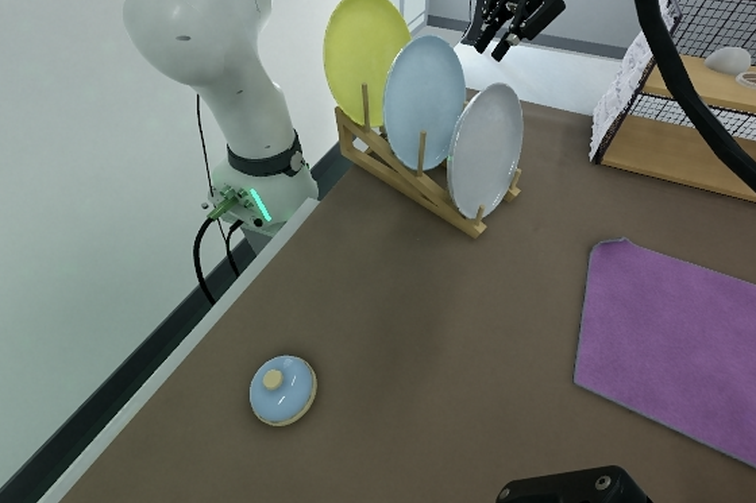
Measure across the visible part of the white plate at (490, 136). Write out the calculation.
Actual span: about 18.6 cm
Edge pixels: (468, 218), (501, 82)
Span in pixels = sqrt((501 - 468)^2 + (218 - 82)^2) = 140 px
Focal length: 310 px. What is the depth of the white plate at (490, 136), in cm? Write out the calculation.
Distance from the camera = focal length * actual span / span in pixels = 310 * 18.6 / 140 = 41.2 cm
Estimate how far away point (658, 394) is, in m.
0.338
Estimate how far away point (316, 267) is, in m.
0.438
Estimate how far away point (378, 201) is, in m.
0.520
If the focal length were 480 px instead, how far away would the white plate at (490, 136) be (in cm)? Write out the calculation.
Distance from the camera = focal length * actual span / span in pixels = 480 * 18.6 / 140 = 63.8 cm
